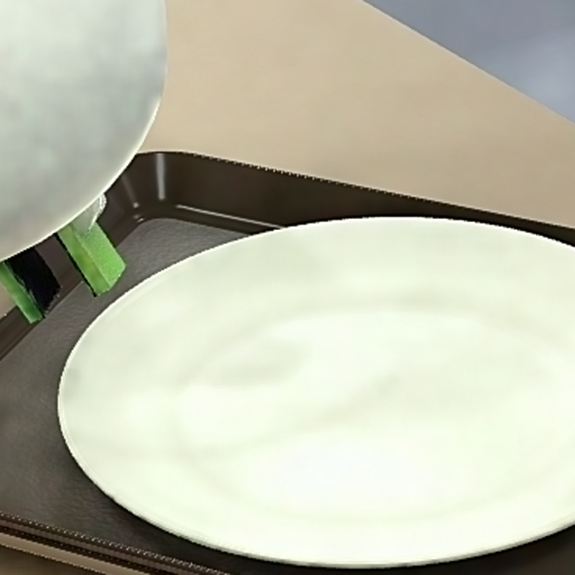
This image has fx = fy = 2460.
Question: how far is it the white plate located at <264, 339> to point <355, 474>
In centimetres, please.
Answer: 11.0 cm

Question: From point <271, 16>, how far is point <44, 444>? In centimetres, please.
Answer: 45.7 cm

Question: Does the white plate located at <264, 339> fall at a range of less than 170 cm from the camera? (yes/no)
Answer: yes

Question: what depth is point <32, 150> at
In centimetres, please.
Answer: 48.5 cm

